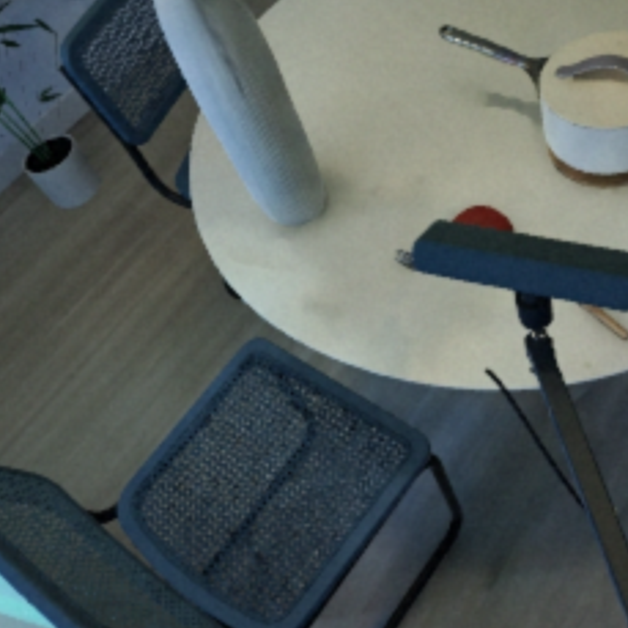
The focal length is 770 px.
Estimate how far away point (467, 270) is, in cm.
57.6
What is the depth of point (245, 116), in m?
0.992
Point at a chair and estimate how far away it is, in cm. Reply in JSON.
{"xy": [193, 612], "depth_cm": 106.5}
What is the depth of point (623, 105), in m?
1.065
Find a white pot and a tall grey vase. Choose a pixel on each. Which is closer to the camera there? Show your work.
White pot: at (563, 135), depth ≈ 110.5 cm
Tall grey vase: at (250, 75), depth ≈ 96.2 cm
Comparison: 96.2 < 110.5
Closer to the camera: tall grey vase
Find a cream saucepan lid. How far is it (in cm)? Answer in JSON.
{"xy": [588, 83], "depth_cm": 109.9}
